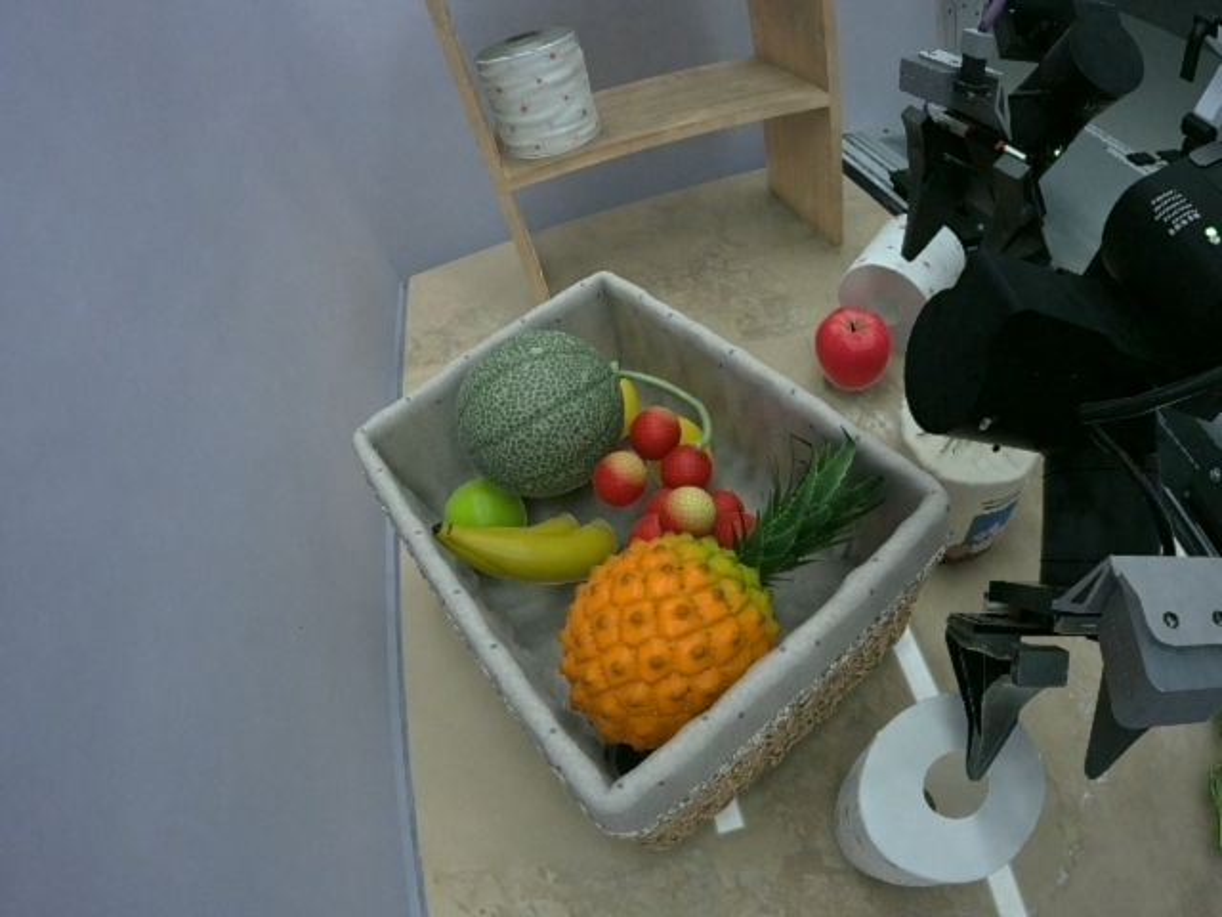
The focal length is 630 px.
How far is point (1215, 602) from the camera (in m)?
0.122
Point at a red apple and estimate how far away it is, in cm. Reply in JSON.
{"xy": [850, 352], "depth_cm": 55.3}
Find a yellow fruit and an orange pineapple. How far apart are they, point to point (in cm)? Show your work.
Yellow fruit: at (547, 553), depth ≈ 40.1 cm
Orange pineapple: at (653, 656), depth ≈ 29.0 cm
Offset in the image plane ≈ 7.0 cm
Depth offset = 40.1 - 29.0 = 11.1 cm
Total distance = √(offset in the image plane² + depth offset²) = √(7.0² + 11.1²) = 13.1 cm
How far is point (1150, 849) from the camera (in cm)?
27.7
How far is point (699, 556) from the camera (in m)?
0.325
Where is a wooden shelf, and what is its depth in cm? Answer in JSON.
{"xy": [632, 115], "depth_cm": 64.2}
